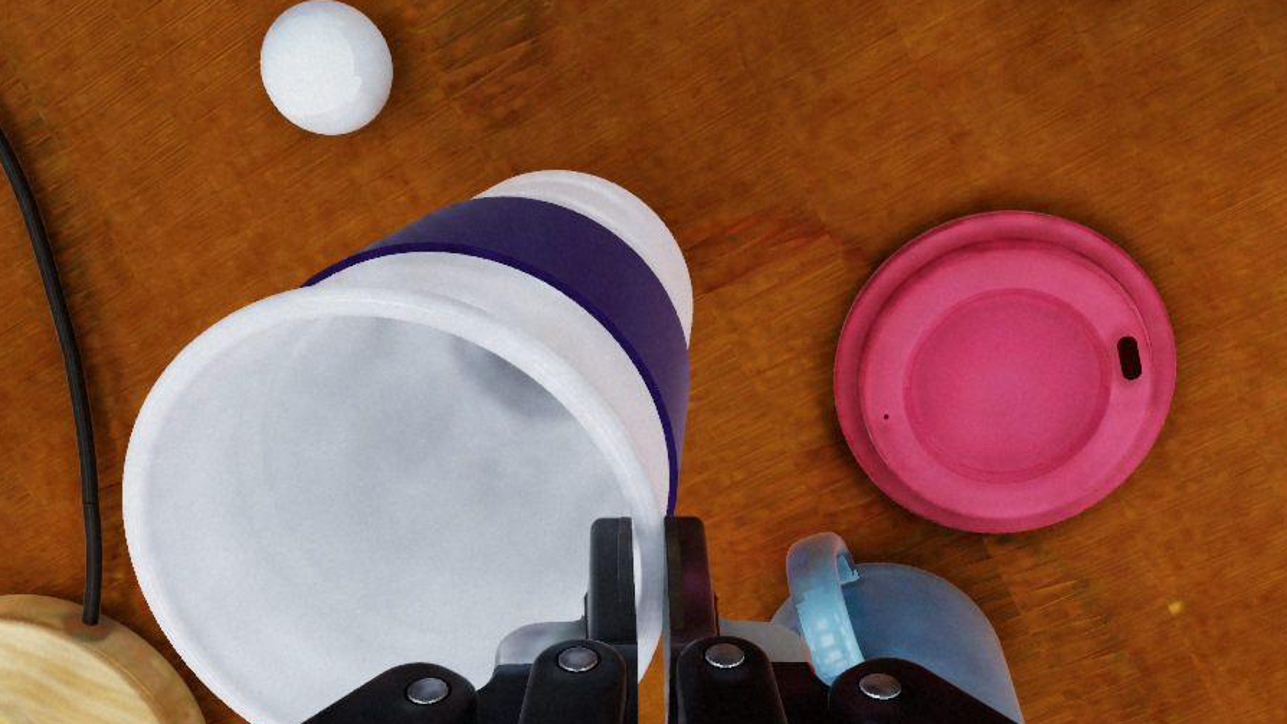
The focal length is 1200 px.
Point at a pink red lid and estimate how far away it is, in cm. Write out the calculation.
Position in the image: (936, 362)
Endpoints: (884, 491), (1124, 251)
Apparent size = sqrt((1124 - 884)^2 + (491 - 251)^2) = 339 px
Actual size ≈ 9.5 cm
Distance = focal length * actual size / apparent size = 1200 * 9.5 / 339 = 33.6 cm
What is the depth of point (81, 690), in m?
0.427
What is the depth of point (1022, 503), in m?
0.348
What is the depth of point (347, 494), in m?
0.261
